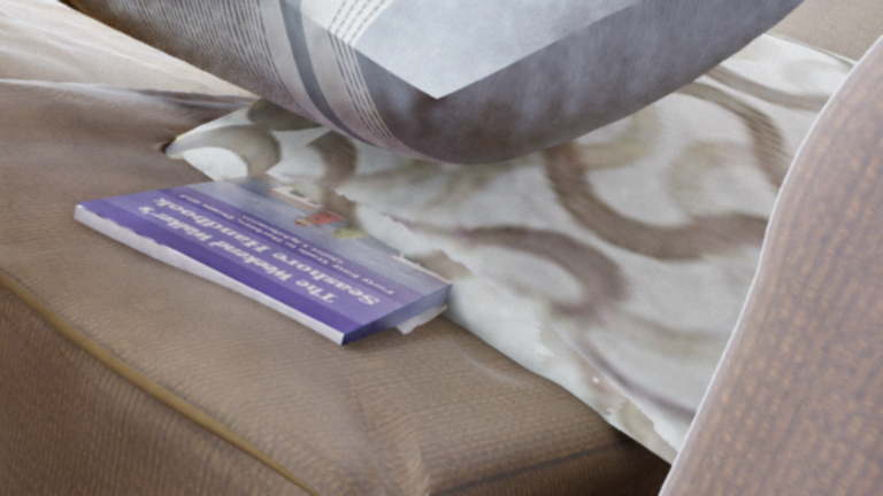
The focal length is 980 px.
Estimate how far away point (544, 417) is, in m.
0.43
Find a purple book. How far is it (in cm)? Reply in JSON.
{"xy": [275, 248], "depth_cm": 49.1}
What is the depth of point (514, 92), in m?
0.40
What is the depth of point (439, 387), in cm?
42.0
